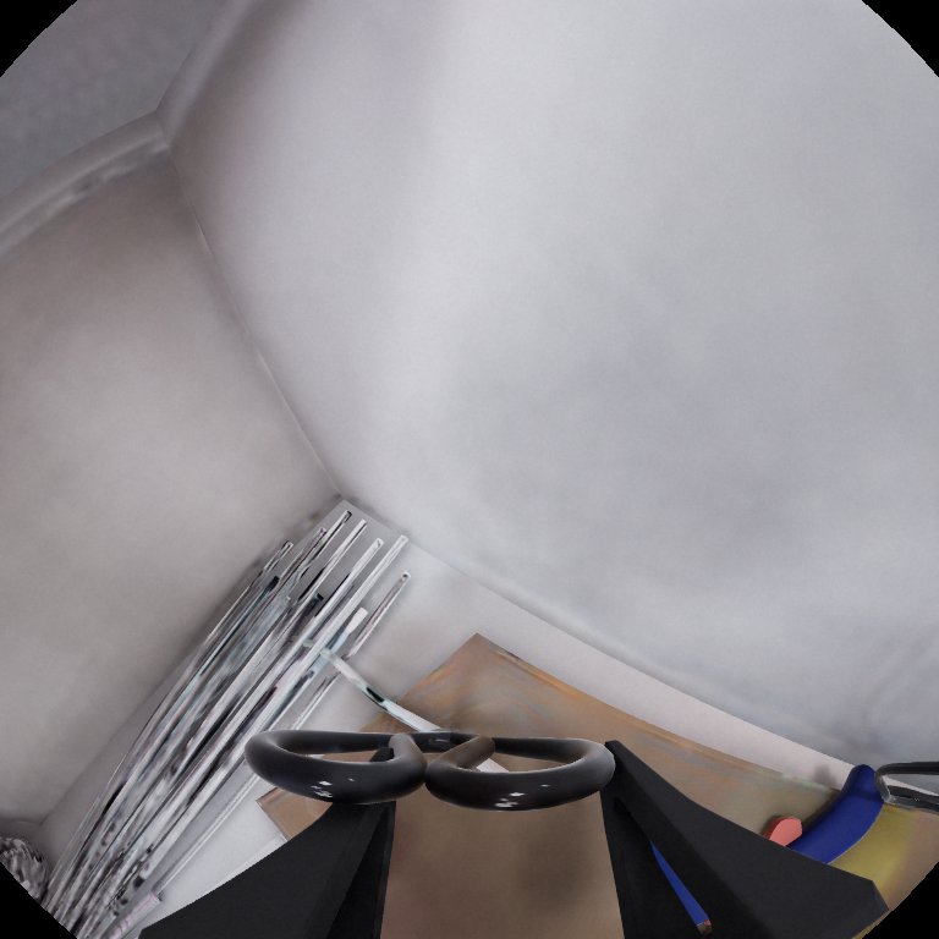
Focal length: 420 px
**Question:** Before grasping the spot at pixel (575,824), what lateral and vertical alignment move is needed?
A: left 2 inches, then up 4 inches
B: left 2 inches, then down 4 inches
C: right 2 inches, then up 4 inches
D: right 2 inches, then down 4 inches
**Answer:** D

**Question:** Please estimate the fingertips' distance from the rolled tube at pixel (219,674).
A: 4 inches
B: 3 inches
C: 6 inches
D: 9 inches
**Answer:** D

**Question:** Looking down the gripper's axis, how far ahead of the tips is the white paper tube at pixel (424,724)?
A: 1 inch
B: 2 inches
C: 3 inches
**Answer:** C

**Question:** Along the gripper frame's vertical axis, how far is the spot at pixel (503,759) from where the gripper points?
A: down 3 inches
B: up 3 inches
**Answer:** A

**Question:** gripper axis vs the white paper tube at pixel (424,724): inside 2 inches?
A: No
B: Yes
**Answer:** A

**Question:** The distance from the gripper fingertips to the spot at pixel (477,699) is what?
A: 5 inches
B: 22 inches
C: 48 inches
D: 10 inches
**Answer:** A

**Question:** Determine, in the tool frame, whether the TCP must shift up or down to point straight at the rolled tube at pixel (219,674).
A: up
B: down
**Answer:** B

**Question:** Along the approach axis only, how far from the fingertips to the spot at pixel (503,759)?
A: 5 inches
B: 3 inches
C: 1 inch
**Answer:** B

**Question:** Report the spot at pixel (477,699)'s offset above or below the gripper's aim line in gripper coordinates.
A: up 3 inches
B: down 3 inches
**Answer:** B

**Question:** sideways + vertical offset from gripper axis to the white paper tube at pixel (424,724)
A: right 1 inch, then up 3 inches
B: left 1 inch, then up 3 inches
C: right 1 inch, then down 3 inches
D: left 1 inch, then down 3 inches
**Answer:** D

